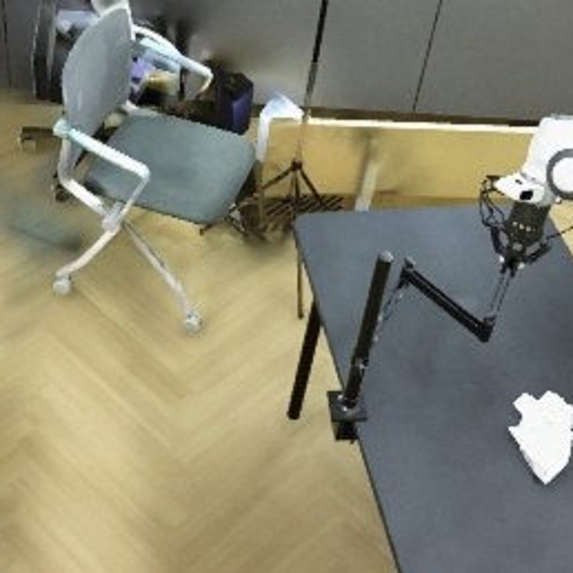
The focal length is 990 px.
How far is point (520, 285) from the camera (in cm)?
241.7
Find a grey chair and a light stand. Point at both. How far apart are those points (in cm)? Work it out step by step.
Grey chair: at (187, 154), depth ≈ 308.2 cm
Light stand: at (294, 196), depth ≈ 326.1 cm
Gap across the image ≈ 35.2 cm
Depth gap = 326.1 - 308.2 = 17.9 cm
Distance = √(gap across the image² + depth gap²) = √(35.2² + 17.9²) = 39.5 cm
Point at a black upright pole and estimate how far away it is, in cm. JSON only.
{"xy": [349, 407], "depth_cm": 205.7}
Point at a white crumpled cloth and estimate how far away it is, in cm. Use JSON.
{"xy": [538, 445], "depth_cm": 202.3}
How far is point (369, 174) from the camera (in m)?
3.47
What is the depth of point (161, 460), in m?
2.79
